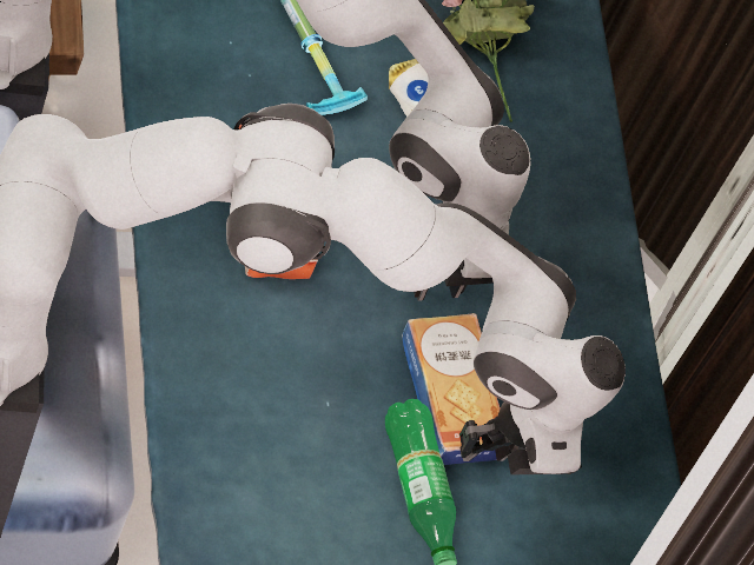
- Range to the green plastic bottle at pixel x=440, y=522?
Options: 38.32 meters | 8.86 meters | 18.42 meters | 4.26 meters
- 4.26 meters
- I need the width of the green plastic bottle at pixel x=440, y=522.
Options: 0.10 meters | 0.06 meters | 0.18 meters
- 0.06 meters
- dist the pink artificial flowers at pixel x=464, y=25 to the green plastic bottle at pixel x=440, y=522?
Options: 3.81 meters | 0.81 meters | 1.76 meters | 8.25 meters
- 0.81 meters
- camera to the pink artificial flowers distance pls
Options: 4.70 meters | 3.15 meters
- 4.70 meters
